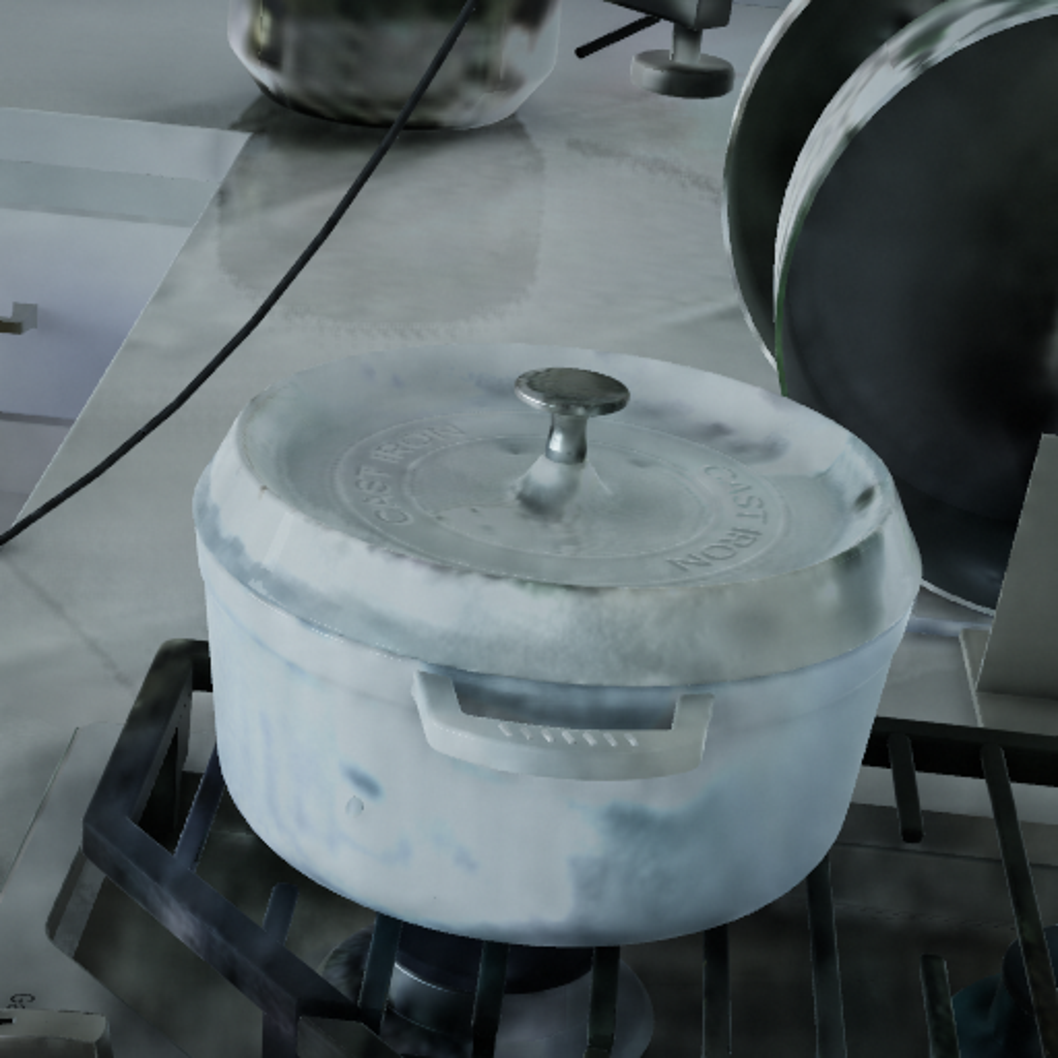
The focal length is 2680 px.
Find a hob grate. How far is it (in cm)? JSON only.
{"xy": [112, 827], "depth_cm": 90.0}
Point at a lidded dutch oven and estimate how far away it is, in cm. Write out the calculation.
Location: (525, 819)
Opposite edges: (215, 723), (853, 788)
Apparent span = √((853 − 215)² + (788 − 723)²) = 641 px
Real span ≈ 20.8 cm
Depth = focal length × real span ÷ apparent span = 2680 × 20.8 ÷ 641 = 87.0 cm
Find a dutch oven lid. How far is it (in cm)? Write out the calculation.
Location: (399, 548)
Opposite edges: (200, 478), (919, 550)
Apparent span = √((919 − 200)² + (550 − 478)²) = 723 px
Real span ≈ 23.2 cm
Depth = focal length × real span ÷ apparent span = 2680 × 23.2 ÷ 723 = 86.0 cm
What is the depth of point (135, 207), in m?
1.991
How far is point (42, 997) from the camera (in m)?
0.869
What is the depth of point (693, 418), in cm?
96.8
